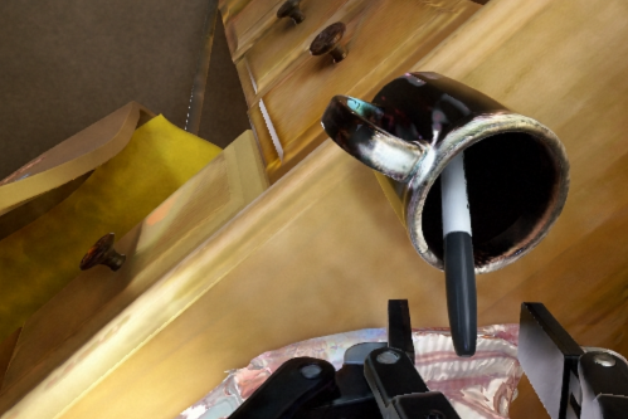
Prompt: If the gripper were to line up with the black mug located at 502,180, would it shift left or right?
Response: Right

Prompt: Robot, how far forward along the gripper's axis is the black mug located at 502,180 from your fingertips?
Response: 8.2 centimeters

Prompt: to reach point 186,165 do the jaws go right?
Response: No

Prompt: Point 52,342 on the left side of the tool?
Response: Yes

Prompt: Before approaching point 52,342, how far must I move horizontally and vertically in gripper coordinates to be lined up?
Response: 25.5 centimeters left, then 9.0 centimeters down

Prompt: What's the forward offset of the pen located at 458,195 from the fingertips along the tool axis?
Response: 4.9 centimeters

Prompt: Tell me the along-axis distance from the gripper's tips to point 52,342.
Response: 16.3 centimeters

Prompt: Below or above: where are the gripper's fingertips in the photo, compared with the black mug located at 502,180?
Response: Below

